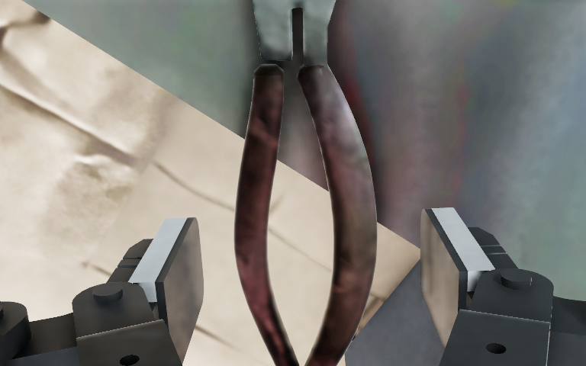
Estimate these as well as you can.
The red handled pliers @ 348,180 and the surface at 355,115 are 17 millimetres apart.
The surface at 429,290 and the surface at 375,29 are 65 millimetres apart.
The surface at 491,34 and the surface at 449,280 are 69 millimetres apart.
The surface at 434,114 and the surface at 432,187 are 21 millimetres apart.
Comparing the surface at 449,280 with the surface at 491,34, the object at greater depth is the surface at 491,34.
